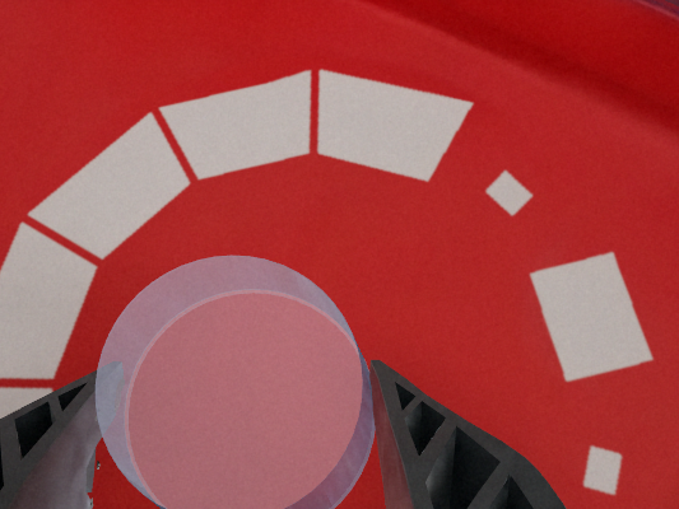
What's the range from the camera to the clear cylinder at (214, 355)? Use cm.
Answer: 11.7
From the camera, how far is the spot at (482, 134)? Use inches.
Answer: 7.3
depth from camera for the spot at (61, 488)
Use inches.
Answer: 4.4
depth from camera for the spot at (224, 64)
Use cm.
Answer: 19.5
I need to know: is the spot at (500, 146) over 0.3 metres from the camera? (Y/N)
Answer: N
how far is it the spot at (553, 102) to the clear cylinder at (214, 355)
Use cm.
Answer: 10.4
